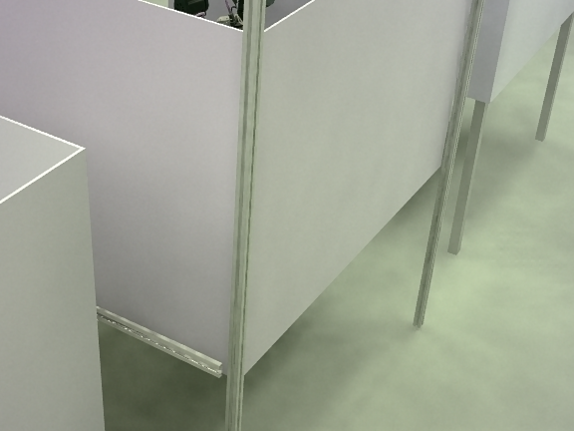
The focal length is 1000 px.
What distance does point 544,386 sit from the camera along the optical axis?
3.44 meters

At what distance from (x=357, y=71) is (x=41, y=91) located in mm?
736

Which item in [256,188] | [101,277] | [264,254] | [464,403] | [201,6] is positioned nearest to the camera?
[256,188]

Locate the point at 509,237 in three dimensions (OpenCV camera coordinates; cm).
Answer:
(92.8, 9.3, 415.8)

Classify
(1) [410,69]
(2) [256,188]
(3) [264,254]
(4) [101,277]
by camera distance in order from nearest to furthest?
(2) [256,188]
(3) [264,254]
(4) [101,277]
(1) [410,69]

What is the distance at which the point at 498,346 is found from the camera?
3599 millimetres

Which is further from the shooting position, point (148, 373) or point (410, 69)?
point (148, 373)

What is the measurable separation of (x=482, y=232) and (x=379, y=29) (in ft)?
6.37

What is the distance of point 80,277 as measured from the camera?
1637 mm

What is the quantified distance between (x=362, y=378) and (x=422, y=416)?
251mm

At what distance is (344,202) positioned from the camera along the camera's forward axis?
261.1cm

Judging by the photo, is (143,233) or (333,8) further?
(143,233)

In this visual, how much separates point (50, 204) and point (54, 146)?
0.353 ft

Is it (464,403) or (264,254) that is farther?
(464,403)

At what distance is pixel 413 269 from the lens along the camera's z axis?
3.94 m

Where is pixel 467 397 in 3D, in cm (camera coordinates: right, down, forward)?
(61.2, 61.6, 338.0)

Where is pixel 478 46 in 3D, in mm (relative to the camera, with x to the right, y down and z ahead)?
(677, -596, 3520)

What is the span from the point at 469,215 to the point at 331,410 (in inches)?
52.74

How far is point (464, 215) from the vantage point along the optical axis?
3.94 meters

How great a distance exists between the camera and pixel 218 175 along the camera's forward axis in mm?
2117

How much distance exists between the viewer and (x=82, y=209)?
62.05 inches

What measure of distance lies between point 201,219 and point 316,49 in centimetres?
44.9

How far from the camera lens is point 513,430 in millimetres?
3268
